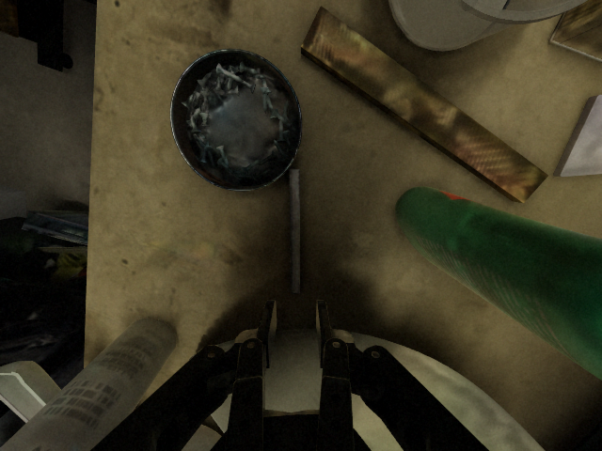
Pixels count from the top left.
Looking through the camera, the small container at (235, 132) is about 15.8 centimeters away.
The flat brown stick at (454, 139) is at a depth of 16.5 centimeters.
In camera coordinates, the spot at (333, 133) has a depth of 17.4 centimeters.
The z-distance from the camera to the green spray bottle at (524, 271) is 8.7 centimeters.
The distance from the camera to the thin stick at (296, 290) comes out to 20.7 centimeters.
